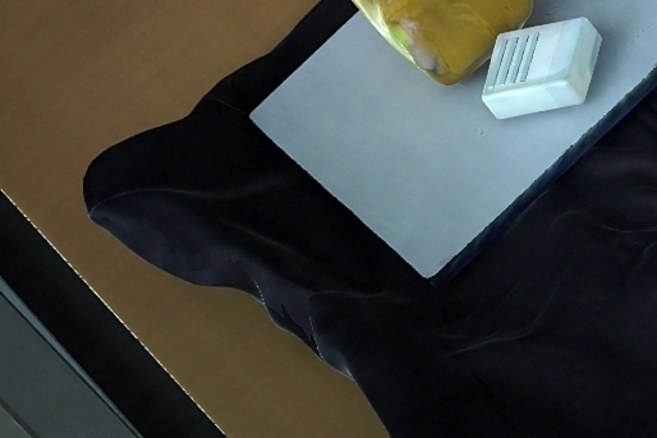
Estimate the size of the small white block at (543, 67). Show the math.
Real span ≈ 5.4 cm
Edge pixels: (487, 78), (596, 57)
Span in the image = sqrt((596 - 487)^2 + (78 - 57)^2) = 111 px
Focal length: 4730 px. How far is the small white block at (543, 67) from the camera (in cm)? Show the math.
Depth = focal length * real span / span in the image = 4730 * 5.4 / 111 = 230.1 cm
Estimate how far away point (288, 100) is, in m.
2.331
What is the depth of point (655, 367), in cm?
206.3
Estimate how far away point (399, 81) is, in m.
2.293
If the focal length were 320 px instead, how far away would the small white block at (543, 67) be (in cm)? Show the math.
Depth = focal length * real span / span in the image = 320 * 5.4 / 111 = 15.6 cm
